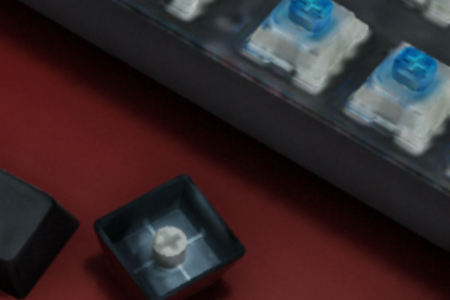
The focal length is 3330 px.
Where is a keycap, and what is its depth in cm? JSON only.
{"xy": [160, 267], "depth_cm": 52.8}
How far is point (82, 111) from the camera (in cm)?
55.0
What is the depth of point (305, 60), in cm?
52.5
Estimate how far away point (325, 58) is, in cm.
52.4
